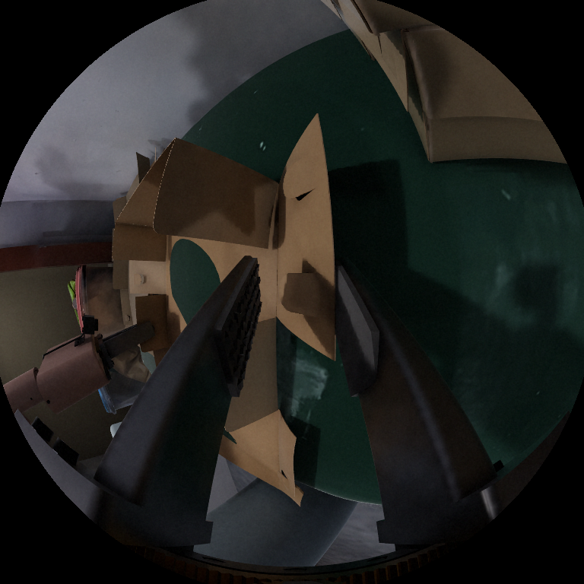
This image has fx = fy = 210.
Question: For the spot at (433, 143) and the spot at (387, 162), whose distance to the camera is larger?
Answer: the spot at (387, 162)

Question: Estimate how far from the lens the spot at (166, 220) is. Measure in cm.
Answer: approx. 9.2 cm

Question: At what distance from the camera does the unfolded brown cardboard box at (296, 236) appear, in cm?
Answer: approx. 10.7 cm

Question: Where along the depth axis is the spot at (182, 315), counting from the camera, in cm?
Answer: approx. 27.0 cm

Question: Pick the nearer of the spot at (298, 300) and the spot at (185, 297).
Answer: the spot at (298, 300)

